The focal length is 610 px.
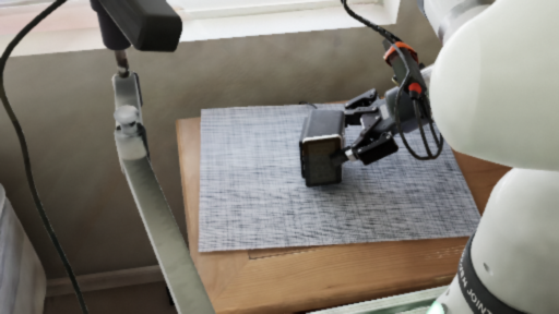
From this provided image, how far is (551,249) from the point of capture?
1.528ft

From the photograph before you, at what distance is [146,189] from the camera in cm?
44.4

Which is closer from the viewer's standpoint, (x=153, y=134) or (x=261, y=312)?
(x=261, y=312)

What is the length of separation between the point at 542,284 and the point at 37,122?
98.0 centimetres

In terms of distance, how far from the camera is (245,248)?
0.91 m

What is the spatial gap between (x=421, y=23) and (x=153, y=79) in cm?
52.9

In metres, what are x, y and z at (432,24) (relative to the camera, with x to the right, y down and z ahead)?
(0.222, -0.192, 0.877)

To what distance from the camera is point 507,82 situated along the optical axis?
379 millimetres

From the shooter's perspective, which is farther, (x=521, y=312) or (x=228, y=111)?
(x=228, y=111)

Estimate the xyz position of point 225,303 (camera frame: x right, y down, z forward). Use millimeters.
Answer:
(-76, 205, 847)

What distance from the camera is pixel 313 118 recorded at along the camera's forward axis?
3.185ft

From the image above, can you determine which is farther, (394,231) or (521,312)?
(394,231)

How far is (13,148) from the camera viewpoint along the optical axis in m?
1.21

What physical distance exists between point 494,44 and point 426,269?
56.8cm

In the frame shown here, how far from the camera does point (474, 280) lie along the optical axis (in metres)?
0.55

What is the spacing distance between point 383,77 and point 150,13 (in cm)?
87.7

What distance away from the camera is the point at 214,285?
34.16 inches
